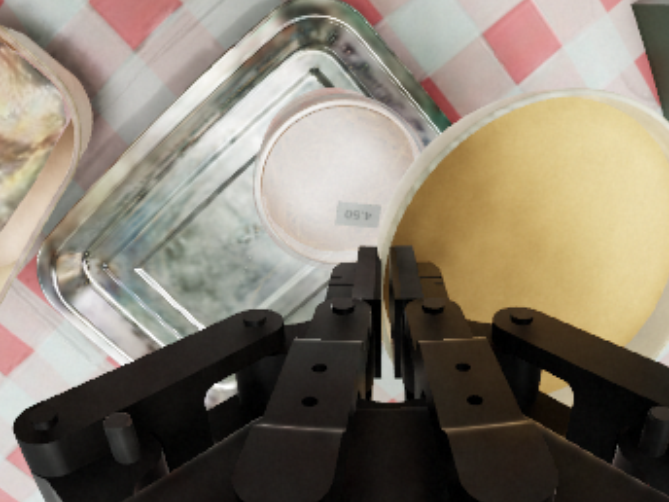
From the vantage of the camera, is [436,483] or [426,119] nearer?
[436,483]

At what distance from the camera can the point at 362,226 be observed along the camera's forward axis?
261mm

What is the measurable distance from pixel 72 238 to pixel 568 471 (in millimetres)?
302

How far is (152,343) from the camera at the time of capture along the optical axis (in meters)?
0.347

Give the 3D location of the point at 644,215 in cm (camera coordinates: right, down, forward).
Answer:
(10.4, -1.0, 16.2)

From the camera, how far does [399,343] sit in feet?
0.415

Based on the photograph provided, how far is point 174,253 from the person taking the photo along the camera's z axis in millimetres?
326

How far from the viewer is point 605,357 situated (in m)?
0.091

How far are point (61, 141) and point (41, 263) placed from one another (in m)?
0.075

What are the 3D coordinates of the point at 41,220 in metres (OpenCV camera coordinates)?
(-0.153, -0.012, 0.257)

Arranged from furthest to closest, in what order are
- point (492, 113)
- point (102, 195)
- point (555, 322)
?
point (102, 195) > point (492, 113) > point (555, 322)

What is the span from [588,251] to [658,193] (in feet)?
0.107

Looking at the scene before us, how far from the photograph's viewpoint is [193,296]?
339 millimetres

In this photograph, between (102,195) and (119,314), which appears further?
(119,314)

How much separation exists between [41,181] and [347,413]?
0.293 meters

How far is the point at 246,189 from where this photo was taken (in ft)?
1.036

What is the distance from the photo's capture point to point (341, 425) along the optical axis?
0.073 metres

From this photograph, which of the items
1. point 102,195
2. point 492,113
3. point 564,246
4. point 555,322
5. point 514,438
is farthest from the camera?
point 102,195

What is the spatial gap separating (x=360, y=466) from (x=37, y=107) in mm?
241

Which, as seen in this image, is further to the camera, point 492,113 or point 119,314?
point 119,314

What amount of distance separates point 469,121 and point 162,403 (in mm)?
101

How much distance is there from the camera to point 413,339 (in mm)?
103

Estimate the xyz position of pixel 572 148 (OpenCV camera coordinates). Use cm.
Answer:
(7.1, -3.0, 15.0)
